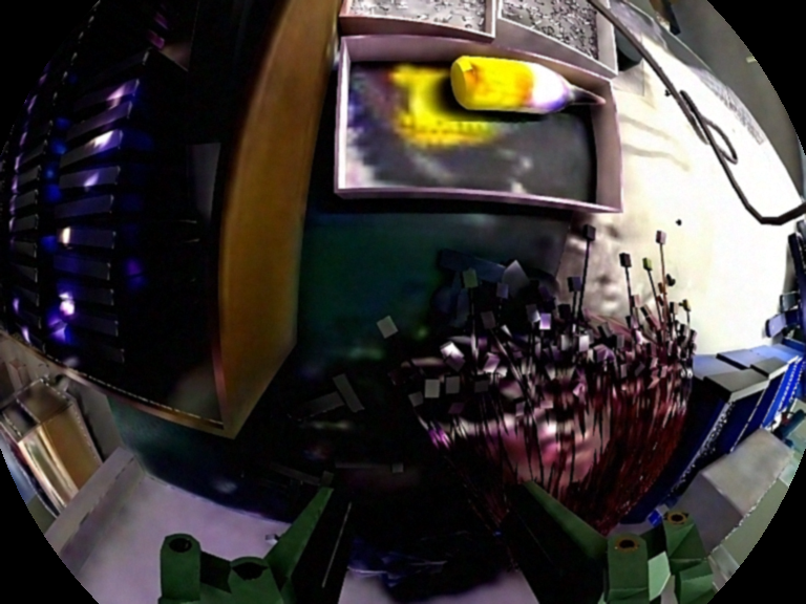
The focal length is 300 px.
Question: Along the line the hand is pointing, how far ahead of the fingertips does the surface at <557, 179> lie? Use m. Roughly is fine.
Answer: Roughly 0.01 metres ahead of the tips.

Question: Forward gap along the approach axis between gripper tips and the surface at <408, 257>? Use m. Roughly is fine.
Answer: 0.03 metres.

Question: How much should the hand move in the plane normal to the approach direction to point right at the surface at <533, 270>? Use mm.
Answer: Move 57 millimetres right and 103 millimetres up.

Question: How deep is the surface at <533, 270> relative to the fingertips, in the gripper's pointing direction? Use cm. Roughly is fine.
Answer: About 3 centimetres along the axis.

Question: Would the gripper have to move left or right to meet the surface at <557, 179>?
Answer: That's right.

